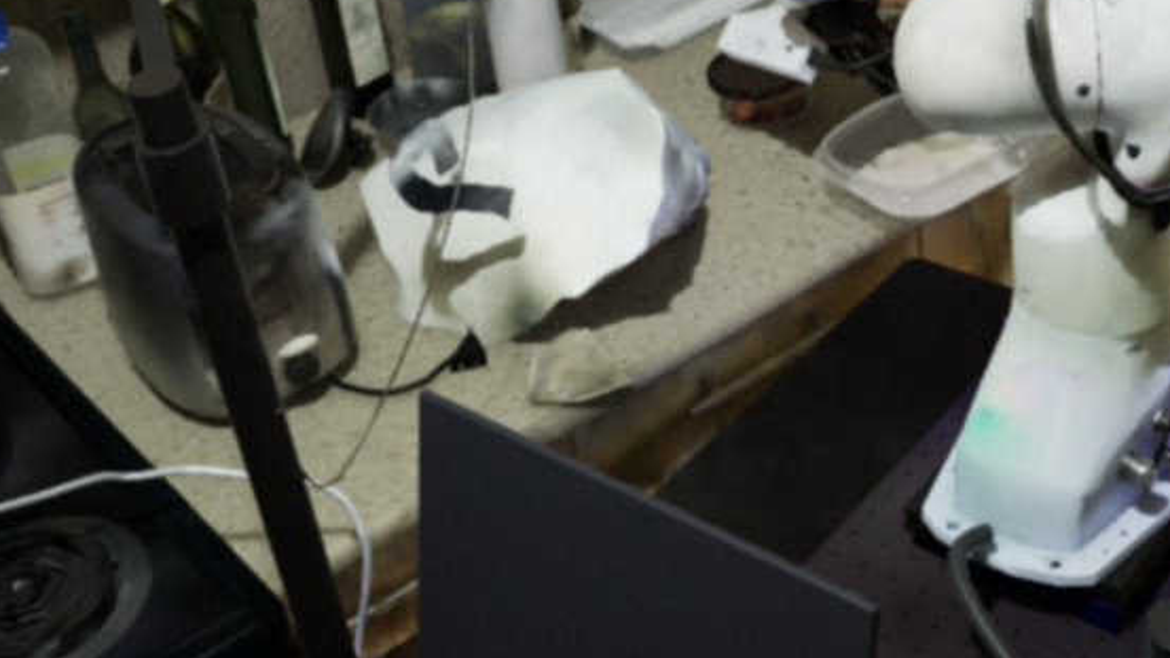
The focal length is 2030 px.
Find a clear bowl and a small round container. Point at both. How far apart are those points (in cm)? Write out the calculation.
Clear bowl: pixel (864, 140), depth ≈ 192.2 cm
Small round container: pixel (777, 119), depth ≈ 200.4 cm
Difference in the image plane ≈ 7.9 cm
Depth difference = 200.4 − 192.2 = 8.2 cm
Distance = √(difference in the image plane² + depth difference²) = √(7.9² + 8.2²) = 11.4 cm
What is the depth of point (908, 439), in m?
1.608
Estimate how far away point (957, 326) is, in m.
1.721
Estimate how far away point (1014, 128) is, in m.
1.310
